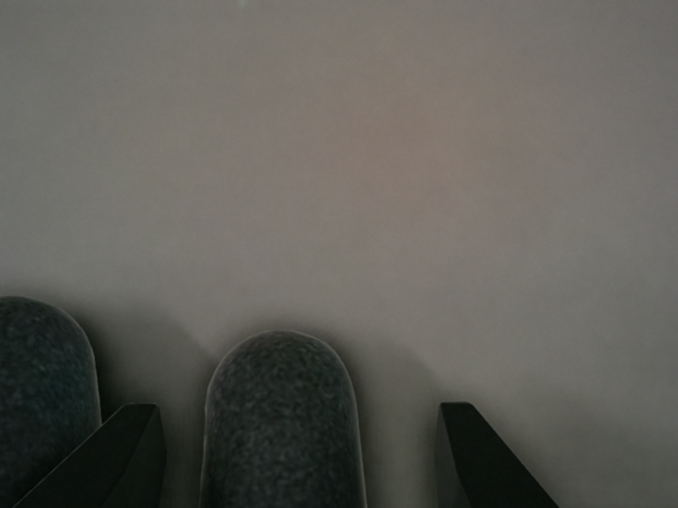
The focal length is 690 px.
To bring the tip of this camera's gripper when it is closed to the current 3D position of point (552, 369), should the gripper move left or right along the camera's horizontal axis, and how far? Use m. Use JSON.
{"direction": "right", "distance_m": 0.038}

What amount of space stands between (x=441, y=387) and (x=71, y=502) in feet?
0.187

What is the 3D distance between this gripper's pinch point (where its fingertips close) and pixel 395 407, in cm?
2.0

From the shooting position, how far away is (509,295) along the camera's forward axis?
0.109m

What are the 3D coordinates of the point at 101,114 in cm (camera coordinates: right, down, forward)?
(-3.9, -2.3, 11.4)

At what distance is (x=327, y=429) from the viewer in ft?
0.276

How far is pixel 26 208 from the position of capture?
112 mm

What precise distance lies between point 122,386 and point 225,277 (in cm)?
2.3

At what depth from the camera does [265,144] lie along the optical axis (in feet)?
0.372

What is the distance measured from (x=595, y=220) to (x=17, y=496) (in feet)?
0.296

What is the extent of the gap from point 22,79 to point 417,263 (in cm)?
7.2

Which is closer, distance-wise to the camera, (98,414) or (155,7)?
(98,414)

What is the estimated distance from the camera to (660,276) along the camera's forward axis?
11.0 cm

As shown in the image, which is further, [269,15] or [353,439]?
[269,15]

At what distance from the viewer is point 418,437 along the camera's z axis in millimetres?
106

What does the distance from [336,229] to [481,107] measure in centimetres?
3.2

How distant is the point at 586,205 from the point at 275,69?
2.20 inches

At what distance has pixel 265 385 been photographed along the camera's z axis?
0.086 meters

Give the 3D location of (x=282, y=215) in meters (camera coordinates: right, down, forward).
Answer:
(-0.009, -0.006, 0.111)

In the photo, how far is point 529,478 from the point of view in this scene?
7.3cm

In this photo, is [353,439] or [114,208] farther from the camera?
[114,208]

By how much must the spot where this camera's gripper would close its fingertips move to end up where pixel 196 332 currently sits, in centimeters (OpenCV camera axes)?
(-1.7, -1.3, 1.7)

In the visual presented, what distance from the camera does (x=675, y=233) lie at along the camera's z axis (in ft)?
0.364

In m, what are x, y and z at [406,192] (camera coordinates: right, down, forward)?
(0.011, -0.010, 0.112)
